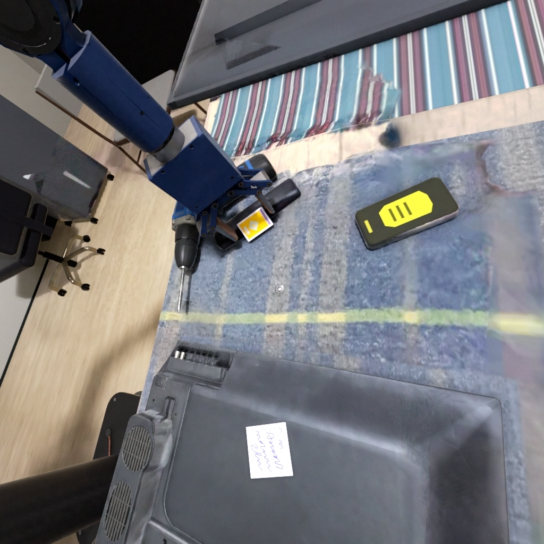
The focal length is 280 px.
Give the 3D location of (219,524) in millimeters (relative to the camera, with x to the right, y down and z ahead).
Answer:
(-60, 287, 316)

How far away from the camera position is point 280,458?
310 mm

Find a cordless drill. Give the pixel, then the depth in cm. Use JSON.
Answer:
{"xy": [190, 230], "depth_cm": 50.8}

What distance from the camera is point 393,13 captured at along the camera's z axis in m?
0.487

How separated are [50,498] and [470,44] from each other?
4.131 ft

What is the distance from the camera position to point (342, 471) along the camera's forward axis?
282mm

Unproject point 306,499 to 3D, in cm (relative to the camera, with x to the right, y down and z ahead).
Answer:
(3.6, 23.6, 28.7)

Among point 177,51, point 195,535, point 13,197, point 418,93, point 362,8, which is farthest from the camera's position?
point 177,51

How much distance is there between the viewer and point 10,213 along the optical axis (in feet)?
5.148

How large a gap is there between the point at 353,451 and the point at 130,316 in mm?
1780

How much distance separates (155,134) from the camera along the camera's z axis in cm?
27.5

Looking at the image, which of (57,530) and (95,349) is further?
(95,349)

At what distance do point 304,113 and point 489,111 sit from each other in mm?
295

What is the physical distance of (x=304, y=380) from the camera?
350 millimetres

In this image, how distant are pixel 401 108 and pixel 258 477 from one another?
561mm

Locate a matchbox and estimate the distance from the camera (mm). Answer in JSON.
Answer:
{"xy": [256, 220], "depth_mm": 473}

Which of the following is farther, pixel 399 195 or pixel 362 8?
pixel 362 8

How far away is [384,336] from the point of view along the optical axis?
0.351 metres

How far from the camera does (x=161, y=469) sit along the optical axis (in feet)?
1.193
